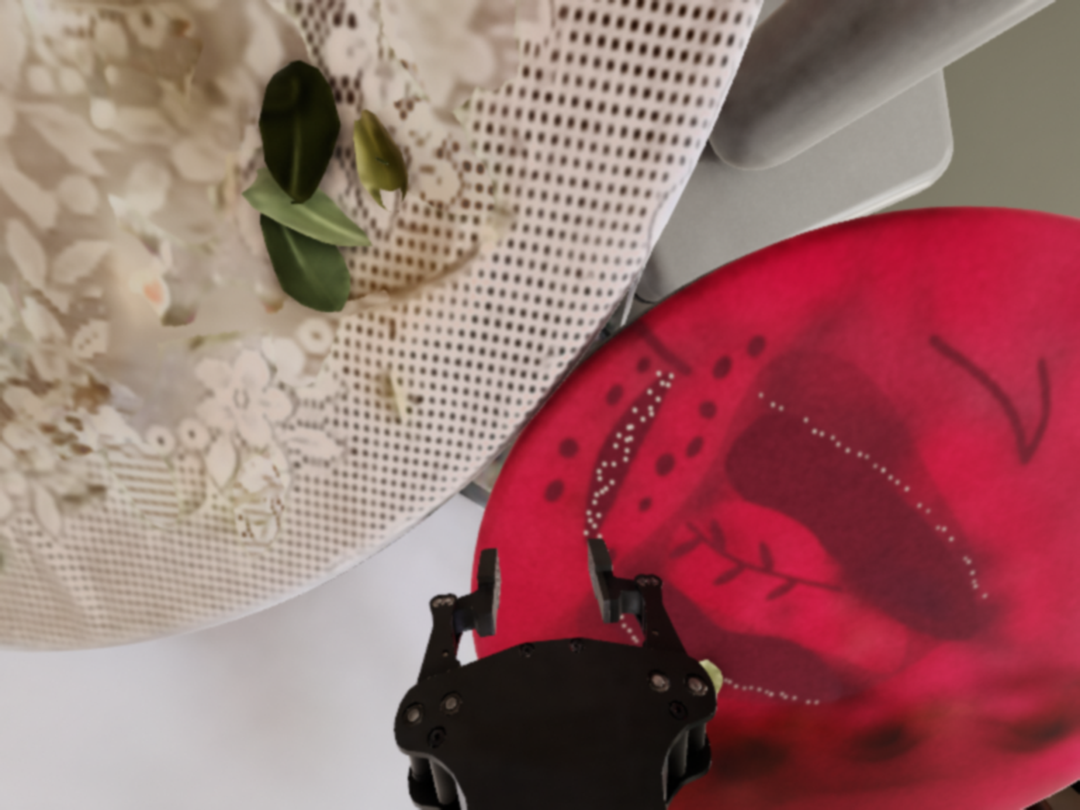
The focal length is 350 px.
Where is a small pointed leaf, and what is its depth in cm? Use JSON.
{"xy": [332, 218], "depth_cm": 18.7}
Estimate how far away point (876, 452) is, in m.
0.214
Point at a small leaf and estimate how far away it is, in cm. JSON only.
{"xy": [371, 155], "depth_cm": 18.0}
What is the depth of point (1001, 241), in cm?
18.2
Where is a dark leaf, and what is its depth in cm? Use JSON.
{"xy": [300, 142], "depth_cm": 17.3}
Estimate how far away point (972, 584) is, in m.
0.235
